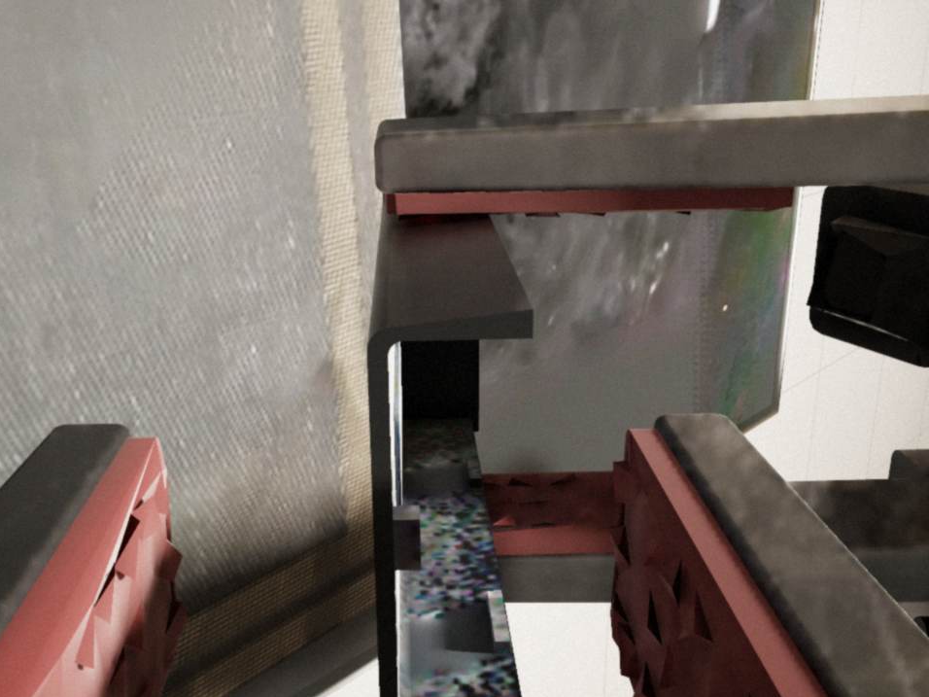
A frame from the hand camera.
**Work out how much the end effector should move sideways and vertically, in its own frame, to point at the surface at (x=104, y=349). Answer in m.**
The in-plane displacement from the gripper axis to the surface at (x=104, y=349) amounts to 0.089 metres to the left and 0.059 metres down.

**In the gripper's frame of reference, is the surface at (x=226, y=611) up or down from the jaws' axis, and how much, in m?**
The TCP, moving up or down in the gripper frame to center on the surface at (x=226, y=611), needs to go 0.167 metres down.

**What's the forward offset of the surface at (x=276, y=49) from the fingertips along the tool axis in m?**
The surface at (x=276, y=49) lies ahead of the gripper tips, along the gripper axis, by 0.280 metres.

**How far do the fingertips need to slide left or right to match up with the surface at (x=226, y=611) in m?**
Compared with the fingertips, the surface at (x=226, y=611) sits off to the side by 0.063 metres to the left.

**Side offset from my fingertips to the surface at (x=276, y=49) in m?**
The lateral offset of the surface at (x=276, y=49) from the gripper fingertips is 0.038 metres to the left.

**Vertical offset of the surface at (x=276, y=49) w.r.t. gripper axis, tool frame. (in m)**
The gripper-frame vertical offset from the gripper line to the surface at (x=276, y=49) comes out to 0.026 metres up.

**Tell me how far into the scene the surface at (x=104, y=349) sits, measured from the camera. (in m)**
Along the camera's viewing axis, the surface at (x=104, y=349) is 0.304 metres out.

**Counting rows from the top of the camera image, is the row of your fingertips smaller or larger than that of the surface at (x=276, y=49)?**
The row number is larger for the fingertips.

